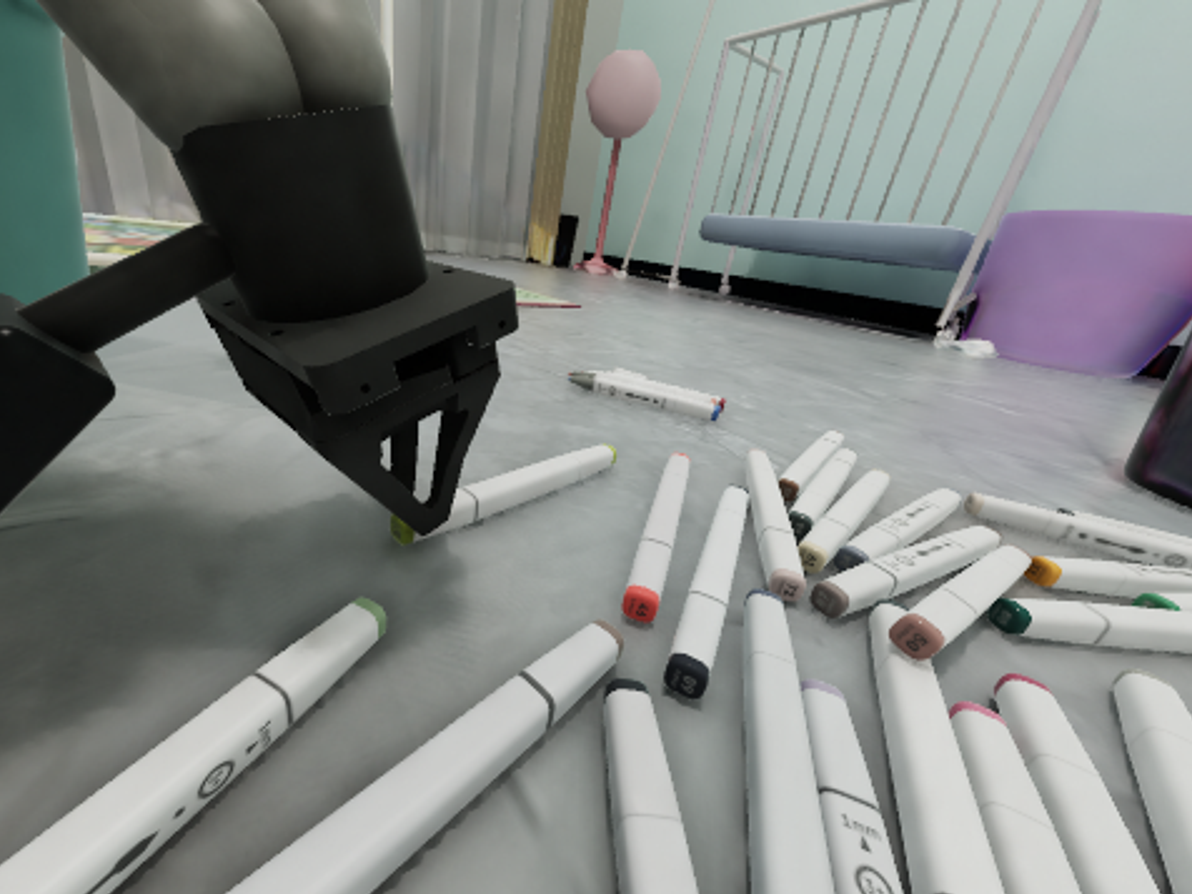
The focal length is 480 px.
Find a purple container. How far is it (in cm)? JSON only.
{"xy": [1118, 299], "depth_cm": 98.8}
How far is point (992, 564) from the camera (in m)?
0.215
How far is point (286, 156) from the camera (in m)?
0.108
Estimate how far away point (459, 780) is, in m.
0.109
